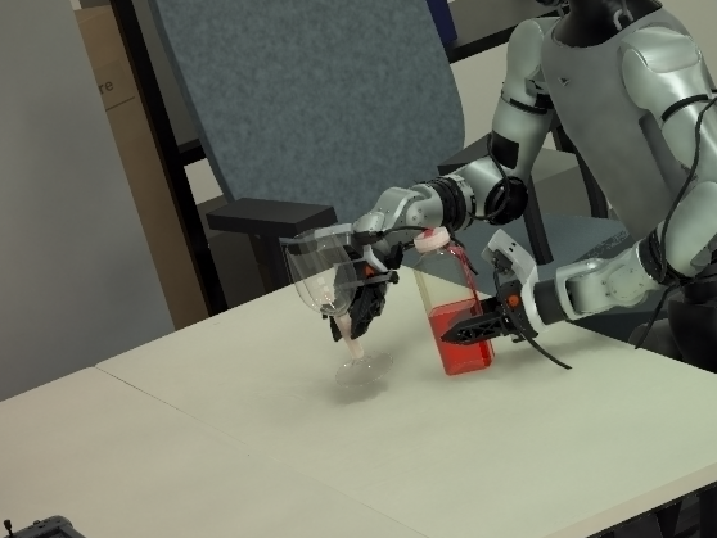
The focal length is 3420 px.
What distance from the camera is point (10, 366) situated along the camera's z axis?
14.269ft

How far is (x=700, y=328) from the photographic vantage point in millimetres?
3934

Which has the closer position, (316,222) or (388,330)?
(388,330)

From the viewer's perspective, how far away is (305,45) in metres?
5.385

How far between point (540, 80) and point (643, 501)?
843mm

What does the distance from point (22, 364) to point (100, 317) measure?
0.117 meters

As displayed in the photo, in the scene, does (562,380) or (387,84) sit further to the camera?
(387,84)

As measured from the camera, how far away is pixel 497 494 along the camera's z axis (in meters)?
3.408

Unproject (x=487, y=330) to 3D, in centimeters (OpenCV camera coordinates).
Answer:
(14.3, 6.8, 378.9)

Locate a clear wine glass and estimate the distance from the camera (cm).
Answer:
(332, 274), 377.0 cm

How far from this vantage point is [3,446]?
4.086 metres

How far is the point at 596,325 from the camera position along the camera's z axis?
4859mm

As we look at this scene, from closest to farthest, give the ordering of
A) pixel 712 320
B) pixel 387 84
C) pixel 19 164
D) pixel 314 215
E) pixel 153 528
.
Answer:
pixel 153 528
pixel 712 320
pixel 19 164
pixel 314 215
pixel 387 84

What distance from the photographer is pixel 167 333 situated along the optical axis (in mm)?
4420

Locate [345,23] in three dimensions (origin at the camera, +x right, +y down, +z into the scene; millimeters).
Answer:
(-21, -389, 5423)

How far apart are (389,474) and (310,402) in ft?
1.131

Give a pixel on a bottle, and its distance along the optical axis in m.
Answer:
[450,281], 3.790 m

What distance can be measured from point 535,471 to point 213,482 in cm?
43.3

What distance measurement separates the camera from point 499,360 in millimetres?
3840
